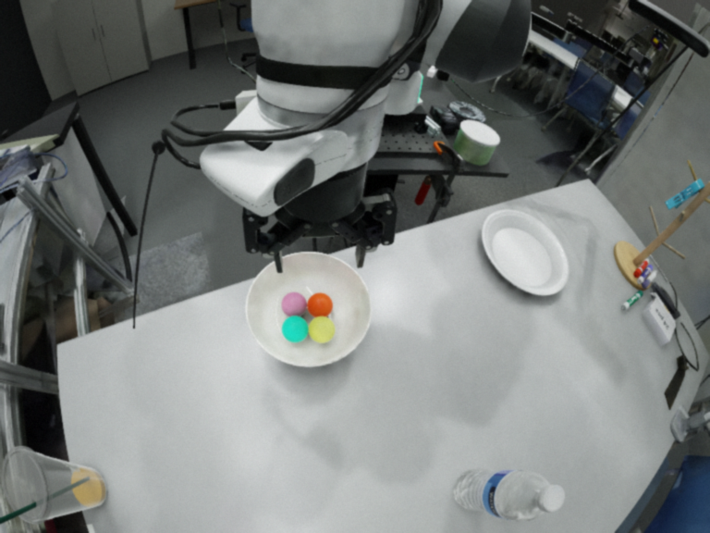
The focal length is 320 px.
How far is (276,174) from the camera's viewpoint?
0.541 ft

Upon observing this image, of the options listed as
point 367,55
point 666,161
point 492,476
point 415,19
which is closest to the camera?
point 367,55

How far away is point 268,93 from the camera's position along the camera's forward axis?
0.534ft

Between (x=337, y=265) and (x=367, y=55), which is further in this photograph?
(x=337, y=265)

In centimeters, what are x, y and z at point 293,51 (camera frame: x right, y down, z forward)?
(-3.1, -10.9, 13.5)

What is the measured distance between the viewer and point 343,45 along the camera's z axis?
132 mm

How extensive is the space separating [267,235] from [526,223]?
60.7cm

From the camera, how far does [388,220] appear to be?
29.9 centimetres

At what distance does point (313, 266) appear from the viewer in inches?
19.65

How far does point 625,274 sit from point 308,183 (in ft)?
2.90

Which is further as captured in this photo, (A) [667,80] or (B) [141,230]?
(A) [667,80]

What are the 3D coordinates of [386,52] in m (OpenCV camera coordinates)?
(0.018, -0.122, 0.154)

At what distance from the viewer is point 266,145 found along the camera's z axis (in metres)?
0.17

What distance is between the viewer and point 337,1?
11.1 centimetres

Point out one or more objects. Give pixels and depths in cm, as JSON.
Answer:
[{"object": "clear plastic cup", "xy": [78, 494], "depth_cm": 22.6}, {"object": "clear plastic water bottle", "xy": [470, 487], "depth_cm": 32.9}, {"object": "yellow ball", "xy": [324, 332], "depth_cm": 44.7}, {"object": "white plate", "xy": [544, 273], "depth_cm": 61.4}, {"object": "green ball", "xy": [296, 324], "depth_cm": 44.4}]

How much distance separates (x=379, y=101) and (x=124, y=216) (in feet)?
5.25

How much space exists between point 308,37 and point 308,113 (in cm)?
4.6

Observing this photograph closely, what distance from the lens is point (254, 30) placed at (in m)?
0.14
